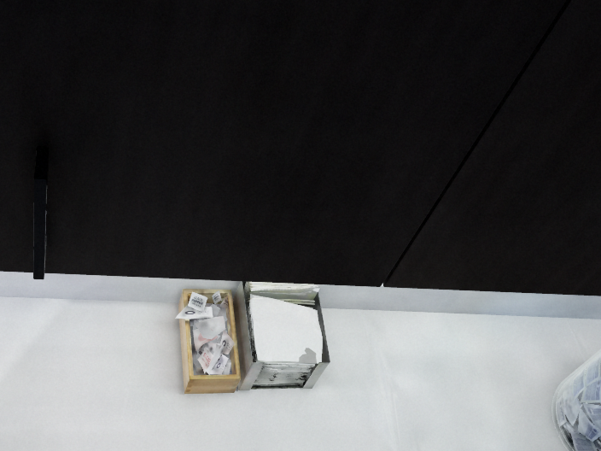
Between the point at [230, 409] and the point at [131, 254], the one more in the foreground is the point at [131, 254].
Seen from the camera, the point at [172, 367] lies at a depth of 4.8 feet.
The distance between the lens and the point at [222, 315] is 5.0 feet.
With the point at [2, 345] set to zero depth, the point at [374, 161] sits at -2.2 feet.
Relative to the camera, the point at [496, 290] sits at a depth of 3.2 feet.
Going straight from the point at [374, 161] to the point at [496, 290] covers 1.0 feet.
